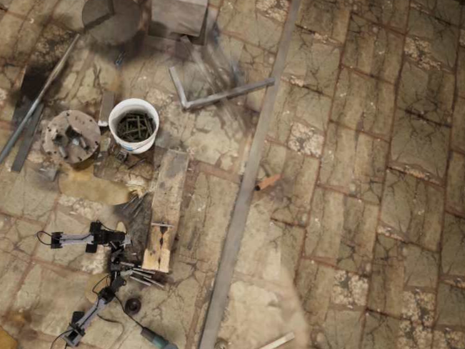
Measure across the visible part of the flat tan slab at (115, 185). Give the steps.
Actual size ≈ 61.6 cm
Endpoints: (59, 173), (146, 192)
Size in the image = √((146 - 59)² + (192 - 173)²) = 89 px
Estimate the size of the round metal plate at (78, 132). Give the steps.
Actual size ≈ 37.9 cm
Endpoints: (70, 110), (70, 163)
Size in the image = 163 - 110 = 53 px
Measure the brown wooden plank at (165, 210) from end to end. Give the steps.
Actual size ≈ 81.6 cm
Endpoints: (155, 270), (176, 150)
Size in the image = √((176 - 155)² + (270 - 150)²) = 122 px
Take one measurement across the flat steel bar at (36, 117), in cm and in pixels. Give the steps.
Actual size ≈ 66.5 cm
Endpoints: (15, 171), (51, 84)
Size in the image = √((51 - 15)² + (171 - 84)²) = 94 px
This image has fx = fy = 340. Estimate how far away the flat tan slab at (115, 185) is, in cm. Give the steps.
Distance = focal length × actual size / size in the image = 340 × 61.6 / 89 = 235.3 cm
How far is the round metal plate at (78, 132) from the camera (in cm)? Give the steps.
Distance = focal length × actual size / size in the image = 340 × 37.9 / 53 = 243.1 cm
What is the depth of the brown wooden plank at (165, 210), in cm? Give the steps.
Distance = focal length × actual size / size in the image = 340 × 81.6 / 122 = 227.4 cm
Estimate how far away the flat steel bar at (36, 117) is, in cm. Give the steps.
Distance = focal length × actual size / size in the image = 340 × 66.5 / 94 = 240.5 cm
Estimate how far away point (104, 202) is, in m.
2.409
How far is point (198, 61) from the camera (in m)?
2.796
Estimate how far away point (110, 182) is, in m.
2.452
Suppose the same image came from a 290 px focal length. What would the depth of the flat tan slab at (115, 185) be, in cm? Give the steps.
Distance = focal length × actual size / size in the image = 290 × 61.6 / 89 = 200.7 cm
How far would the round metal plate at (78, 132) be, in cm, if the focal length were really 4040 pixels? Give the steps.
Distance = focal length × actual size / size in the image = 4040 × 37.9 / 53 = 2889.0 cm
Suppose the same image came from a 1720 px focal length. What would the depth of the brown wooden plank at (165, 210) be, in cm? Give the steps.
Distance = focal length × actual size / size in the image = 1720 × 81.6 / 122 = 1150.4 cm
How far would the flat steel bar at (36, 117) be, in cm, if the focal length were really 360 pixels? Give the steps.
Distance = focal length × actual size / size in the image = 360 × 66.5 / 94 = 254.7 cm
